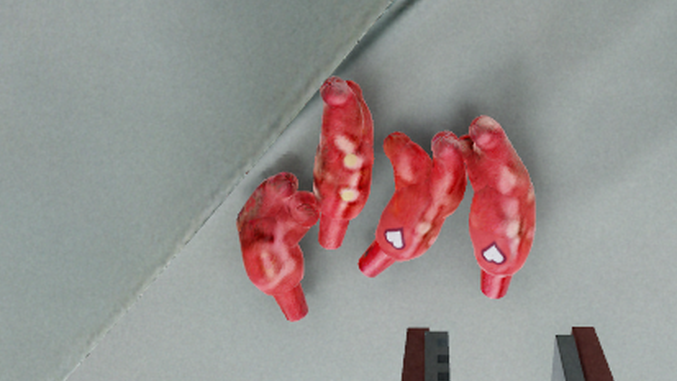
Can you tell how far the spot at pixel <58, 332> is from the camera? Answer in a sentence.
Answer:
The camera is 21.9 cm from the spot at pixel <58, 332>.
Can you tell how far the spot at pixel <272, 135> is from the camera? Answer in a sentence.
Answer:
The camera is 17.1 cm from the spot at pixel <272, 135>.
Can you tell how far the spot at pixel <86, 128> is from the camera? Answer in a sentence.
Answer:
The camera is 19.4 cm from the spot at pixel <86, 128>.
